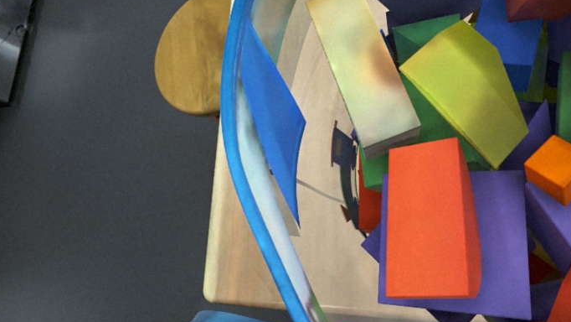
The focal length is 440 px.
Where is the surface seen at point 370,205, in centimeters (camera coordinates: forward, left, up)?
(33.9, -6.6, -3.5)

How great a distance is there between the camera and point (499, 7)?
0.916 ft

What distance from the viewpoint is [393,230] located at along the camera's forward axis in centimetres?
21.4

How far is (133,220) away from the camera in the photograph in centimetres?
182.1

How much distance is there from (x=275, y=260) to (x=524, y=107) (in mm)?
210

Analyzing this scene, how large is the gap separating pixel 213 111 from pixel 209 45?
168 mm

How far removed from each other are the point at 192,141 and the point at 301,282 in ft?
5.34

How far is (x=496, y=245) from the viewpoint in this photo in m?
0.22

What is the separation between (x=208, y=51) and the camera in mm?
1020

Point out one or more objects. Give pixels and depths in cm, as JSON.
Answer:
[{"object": "yellow block", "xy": [462, 54], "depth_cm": 22.5}, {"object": "pale block", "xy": [366, 75], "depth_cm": 25.4}, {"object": "small orange cube", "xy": [569, 168], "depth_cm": 19.2}, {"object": "red block", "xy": [426, 184], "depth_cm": 21.7}]

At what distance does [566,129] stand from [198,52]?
89.7 centimetres

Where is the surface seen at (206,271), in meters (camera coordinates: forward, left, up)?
(0.510, 0.092, -0.127)

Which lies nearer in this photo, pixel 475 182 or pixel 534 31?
pixel 475 182

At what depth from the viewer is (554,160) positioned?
0.20 metres

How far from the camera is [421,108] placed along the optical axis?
28.5 cm

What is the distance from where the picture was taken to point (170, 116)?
1.89 metres

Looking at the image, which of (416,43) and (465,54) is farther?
(416,43)

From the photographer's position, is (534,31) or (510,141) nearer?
(510,141)
